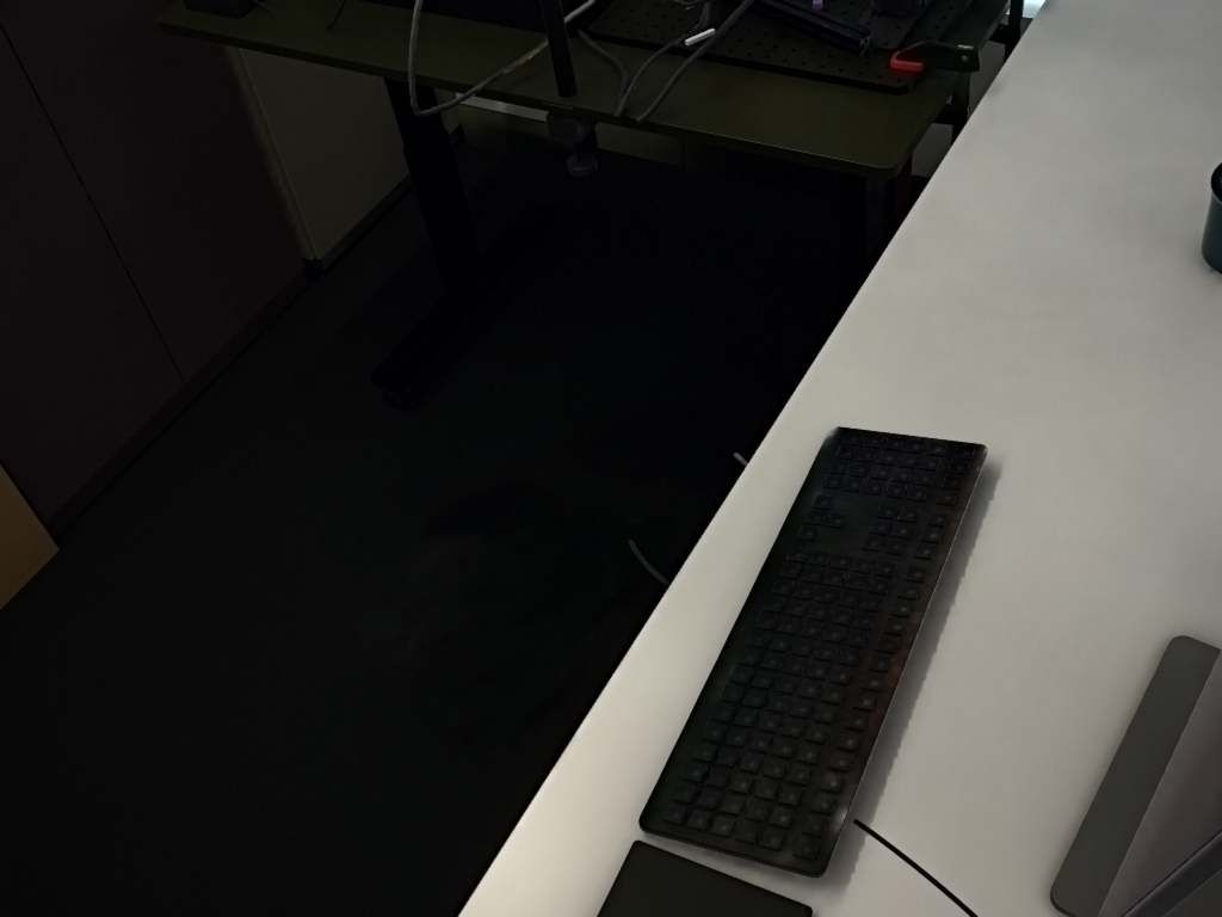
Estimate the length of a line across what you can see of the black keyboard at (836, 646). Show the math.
Real size ≈ 15.1 cm
Edges: (741, 610), (903, 672)
Size in the image = sqrt((903 - 741)^2 + (672 - 610)^2) = 173 px
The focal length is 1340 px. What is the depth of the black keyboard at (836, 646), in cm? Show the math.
Depth = focal length * real size / size in the image = 1340 * 15.1 / 173 = 117.0 cm
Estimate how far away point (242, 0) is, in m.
1.998
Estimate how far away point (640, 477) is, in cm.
243.6
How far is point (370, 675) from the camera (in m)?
2.219
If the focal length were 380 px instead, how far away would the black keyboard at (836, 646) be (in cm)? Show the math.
Depth = focal length * real size / size in the image = 380 * 15.1 / 173 = 33.2 cm
